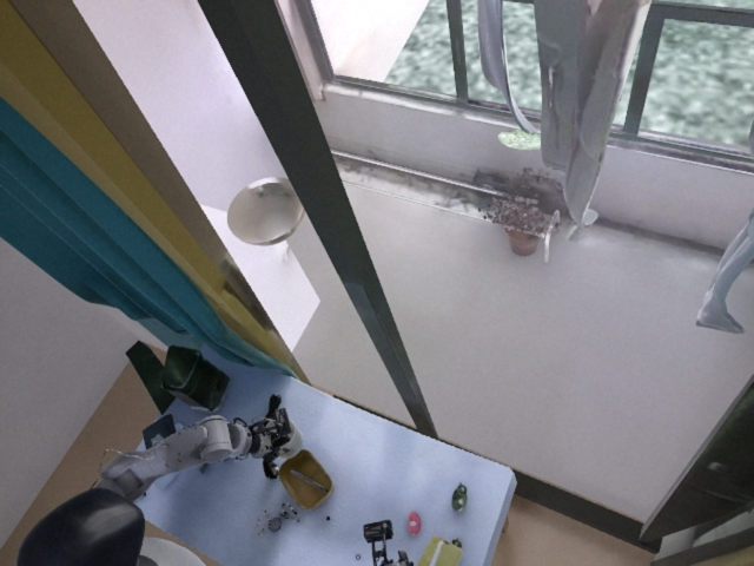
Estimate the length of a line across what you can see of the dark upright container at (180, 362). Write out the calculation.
Physical size ≈ 15.0 cm
Edges: (179, 399), (206, 359)
Size in pixels = √((206 − 179)² + (399 − 359)²) = 48 px
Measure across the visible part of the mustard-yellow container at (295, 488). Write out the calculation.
Physical size ≈ 12.9 cm
Edges: (288, 494), (323, 468)
Size in pixels = √((323 − 288)² + (494 − 468)²) = 44 px
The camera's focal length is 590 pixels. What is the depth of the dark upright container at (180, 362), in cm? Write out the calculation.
Depth = focal length × physical size ÷ size in pixels = 590 × 15.0 ÷ 48 = 184.4 cm
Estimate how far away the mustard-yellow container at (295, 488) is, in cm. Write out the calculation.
Depth = focal length × physical size ÷ size in pixels = 590 × 12.9 ÷ 44 = 173.0 cm
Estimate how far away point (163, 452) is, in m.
1.514
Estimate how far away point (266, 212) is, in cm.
262.2
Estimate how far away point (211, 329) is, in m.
1.590
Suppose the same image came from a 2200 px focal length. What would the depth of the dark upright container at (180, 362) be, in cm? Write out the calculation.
Depth = focal length × physical size ÷ size in pixels = 2200 × 15.0 ÷ 48 = 687.5 cm
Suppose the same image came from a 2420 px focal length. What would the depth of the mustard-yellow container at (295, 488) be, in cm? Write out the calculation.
Depth = focal length × physical size ÷ size in pixels = 2420 × 12.9 ÷ 44 = 709.5 cm
